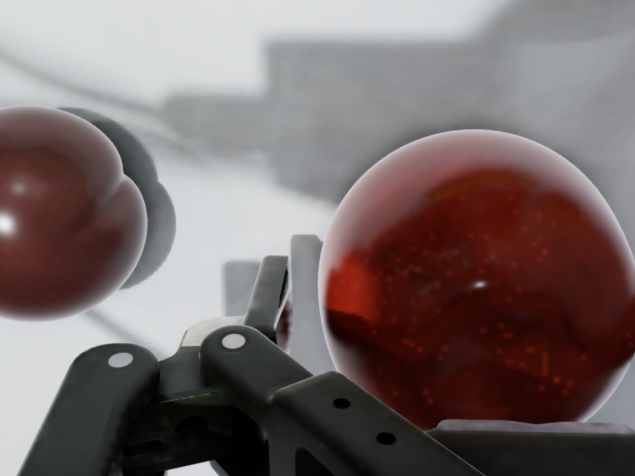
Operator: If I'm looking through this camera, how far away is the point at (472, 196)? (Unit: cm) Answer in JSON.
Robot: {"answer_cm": 12}
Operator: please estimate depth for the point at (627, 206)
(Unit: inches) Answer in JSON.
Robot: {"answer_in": 7}
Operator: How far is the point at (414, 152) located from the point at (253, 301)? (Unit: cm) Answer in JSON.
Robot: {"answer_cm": 5}
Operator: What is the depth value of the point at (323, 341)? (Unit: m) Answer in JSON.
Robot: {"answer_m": 0.20}
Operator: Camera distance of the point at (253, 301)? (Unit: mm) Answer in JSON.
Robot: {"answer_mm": 133}
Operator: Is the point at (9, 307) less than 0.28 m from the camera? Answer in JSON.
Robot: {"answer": true}
